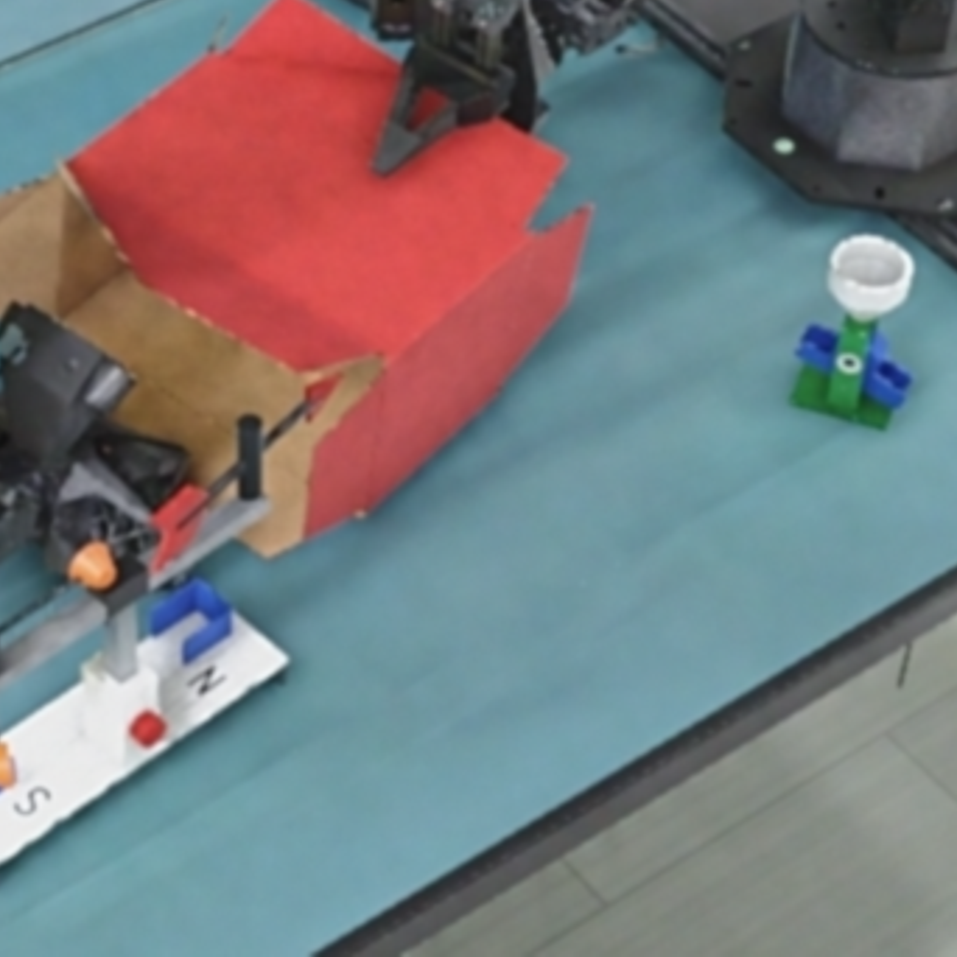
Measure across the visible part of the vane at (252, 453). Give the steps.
Actual span: about 13.5 cm
Opposite edges: (151, 572), (316, 380)
Span in the image = sqrt((316 - 151)^2 + (572 - 380)^2) = 253 px
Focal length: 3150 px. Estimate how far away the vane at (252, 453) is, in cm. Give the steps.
Depth = focal length * actual span / span in the image = 3150 * 13.5 / 253 = 168.1 cm
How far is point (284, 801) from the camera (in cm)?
166.3
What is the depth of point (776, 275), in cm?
196.4
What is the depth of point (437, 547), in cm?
179.4
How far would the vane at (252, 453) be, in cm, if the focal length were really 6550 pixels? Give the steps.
Depth = focal length * actual span / span in the image = 6550 * 13.5 / 253 = 349.5 cm
